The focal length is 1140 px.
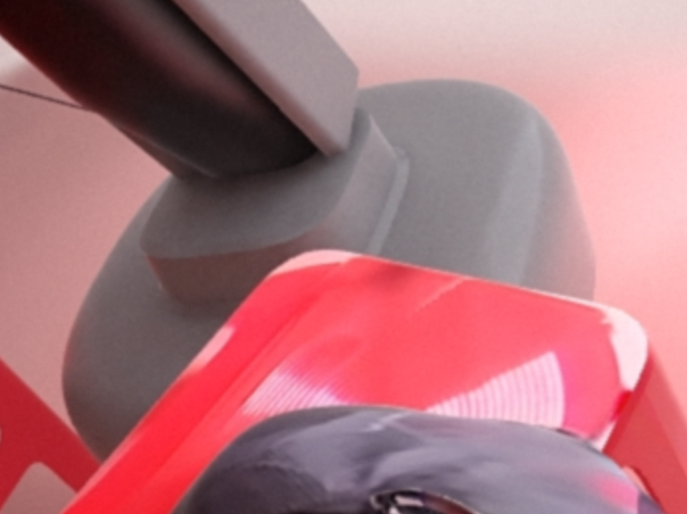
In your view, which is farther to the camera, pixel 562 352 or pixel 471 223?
pixel 471 223

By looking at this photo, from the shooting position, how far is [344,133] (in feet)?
3.772

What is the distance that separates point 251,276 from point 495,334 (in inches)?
18.92

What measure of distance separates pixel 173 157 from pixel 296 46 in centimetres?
20.6

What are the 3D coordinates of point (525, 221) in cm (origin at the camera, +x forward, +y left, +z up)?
(111.7, -17.9, 3.5)

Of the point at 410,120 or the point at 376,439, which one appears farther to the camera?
the point at 410,120

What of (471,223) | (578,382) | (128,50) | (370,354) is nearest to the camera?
(578,382)

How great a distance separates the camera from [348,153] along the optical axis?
114.4cm

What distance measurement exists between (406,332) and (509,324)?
0.069 m

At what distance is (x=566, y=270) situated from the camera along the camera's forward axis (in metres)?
1.158

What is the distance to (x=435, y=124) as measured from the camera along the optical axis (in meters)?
1.262

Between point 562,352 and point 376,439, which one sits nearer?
point 376,439

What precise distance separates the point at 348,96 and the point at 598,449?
25.39 inches

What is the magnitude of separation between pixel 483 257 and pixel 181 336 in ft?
1.036

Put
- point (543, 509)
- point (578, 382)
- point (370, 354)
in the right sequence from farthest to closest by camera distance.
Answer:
point (370, 354), point (578, 382), point (543, 509)

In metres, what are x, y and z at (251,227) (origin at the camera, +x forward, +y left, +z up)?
(1.119, 0.089, 0.029)

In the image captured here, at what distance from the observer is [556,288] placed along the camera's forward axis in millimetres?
1125

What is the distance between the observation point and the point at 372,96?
136.6cm

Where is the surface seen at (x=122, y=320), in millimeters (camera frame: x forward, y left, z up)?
(1234, 232, -66)

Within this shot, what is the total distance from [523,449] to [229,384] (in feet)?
0.800

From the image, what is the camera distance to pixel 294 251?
43.00 inches

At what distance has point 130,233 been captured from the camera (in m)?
1.368

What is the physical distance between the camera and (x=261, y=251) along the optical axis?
43.21 inches
